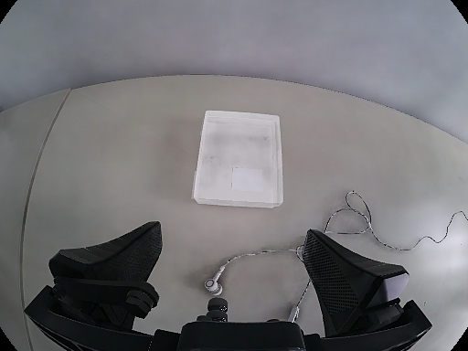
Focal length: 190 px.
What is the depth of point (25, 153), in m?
0.21
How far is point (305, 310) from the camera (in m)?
0.17
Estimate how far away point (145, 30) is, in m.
0.19
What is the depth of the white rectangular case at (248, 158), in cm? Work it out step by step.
Physical span: about 8.9 cm
Edges: (198, 156), (282, 161)
Apparent span = sqrt((282 - 198)^2 + (161 - 156)^2) = 84 px
Depth = focal length * physical span / apparent span = 190 * 8.9 / 84 = 20.1 cm
